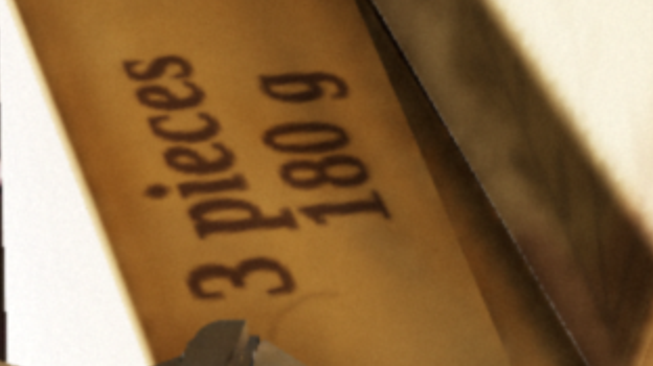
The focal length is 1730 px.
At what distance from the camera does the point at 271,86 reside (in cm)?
23.2

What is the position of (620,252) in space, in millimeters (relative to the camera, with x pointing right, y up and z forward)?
(32, -8, 190)

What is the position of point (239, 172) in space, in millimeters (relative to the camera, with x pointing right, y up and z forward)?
(-11, 1, 219)

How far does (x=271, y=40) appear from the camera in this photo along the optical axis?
23.9 centimetres

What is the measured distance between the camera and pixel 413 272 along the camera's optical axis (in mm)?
209

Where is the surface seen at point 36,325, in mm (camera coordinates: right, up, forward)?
(-43, -21, 259)

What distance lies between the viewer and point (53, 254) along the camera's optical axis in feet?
0.781

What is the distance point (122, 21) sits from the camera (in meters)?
0.239

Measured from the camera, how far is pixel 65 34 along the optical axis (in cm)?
23.6

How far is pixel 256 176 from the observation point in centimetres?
21.9

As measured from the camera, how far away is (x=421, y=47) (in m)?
0.233

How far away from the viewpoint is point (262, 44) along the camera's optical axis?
9.36 inches
